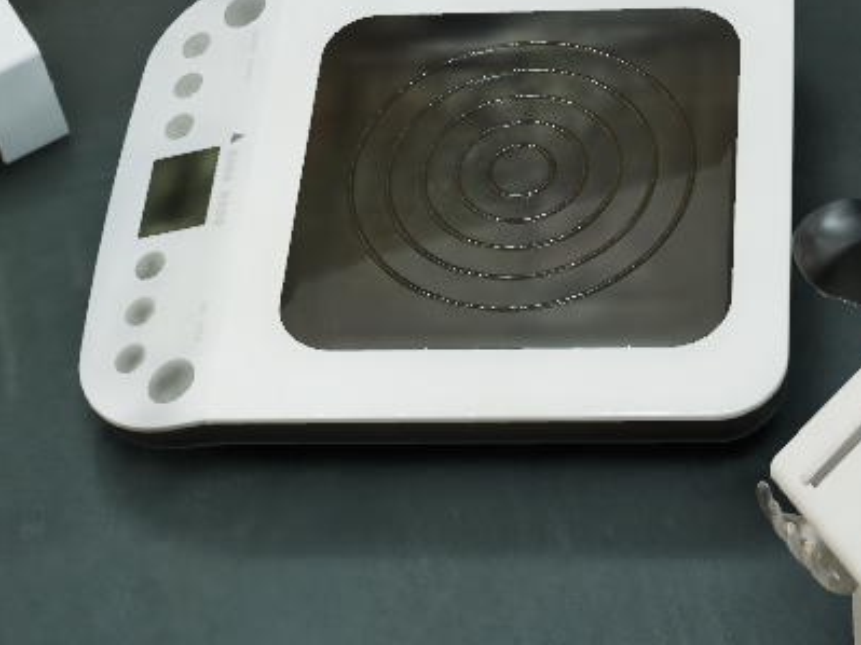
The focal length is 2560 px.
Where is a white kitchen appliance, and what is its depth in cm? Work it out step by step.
Location: (292, 154)
Edge pixels: (110, 204), (791, 196)
Size in pixels = √((791 − 110)² + (204 − 196)²) = 681 px
True size ≈ 18.1 cm
Depth = focal length × true size ÷ size in pixels = 2560 × 18.1 ÷ 681 = 68.0 cm
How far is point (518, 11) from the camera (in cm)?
69.4
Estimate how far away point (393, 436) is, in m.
0.621
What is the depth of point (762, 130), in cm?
65.8
